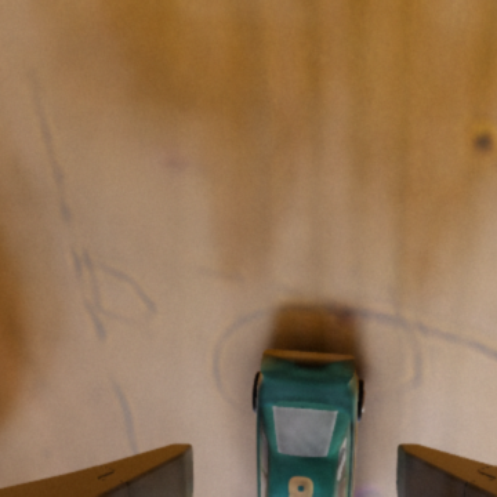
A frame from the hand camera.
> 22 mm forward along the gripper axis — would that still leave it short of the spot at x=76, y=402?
Yes.
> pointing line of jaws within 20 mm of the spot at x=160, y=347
No.
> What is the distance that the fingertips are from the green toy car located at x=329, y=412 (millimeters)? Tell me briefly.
About 17 mm straight-line.
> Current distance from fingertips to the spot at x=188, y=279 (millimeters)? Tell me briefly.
Roughly 47 mm.
